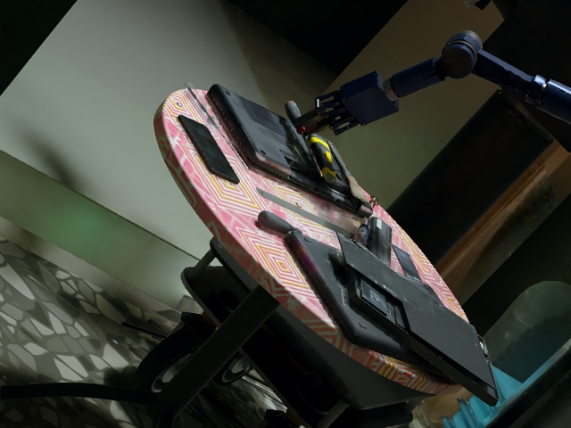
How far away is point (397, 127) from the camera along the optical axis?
5.18 m

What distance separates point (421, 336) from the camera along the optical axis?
333.2cm

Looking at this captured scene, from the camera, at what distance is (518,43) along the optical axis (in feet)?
13.03

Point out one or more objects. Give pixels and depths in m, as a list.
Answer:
- black laptop (323, 273): 3.332 m
- steel ruler (334, 228): 3.632 m
- dark grey disassembled laptop (389, 310): 3.365 m
- black phone (197, 137): 3.469 m

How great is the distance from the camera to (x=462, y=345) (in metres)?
3.44

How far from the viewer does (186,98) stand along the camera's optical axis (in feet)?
11.88

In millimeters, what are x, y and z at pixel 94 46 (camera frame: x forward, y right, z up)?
(5257, -511, 447)

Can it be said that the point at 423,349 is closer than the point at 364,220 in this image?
Yes

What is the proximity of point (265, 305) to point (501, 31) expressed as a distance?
80.6cm

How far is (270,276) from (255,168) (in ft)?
1.28

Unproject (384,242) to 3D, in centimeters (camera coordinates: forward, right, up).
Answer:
(370.9, 18.8, -5.5)

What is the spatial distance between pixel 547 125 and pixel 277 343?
0.73 meters

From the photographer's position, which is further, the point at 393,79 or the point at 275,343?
the point at 275,343

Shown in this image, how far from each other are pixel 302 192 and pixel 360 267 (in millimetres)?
335

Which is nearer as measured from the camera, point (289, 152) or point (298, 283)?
point (298, 283)

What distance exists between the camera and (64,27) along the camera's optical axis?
521.4cm

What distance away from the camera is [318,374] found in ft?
12.88

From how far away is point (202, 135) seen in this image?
350.0cm
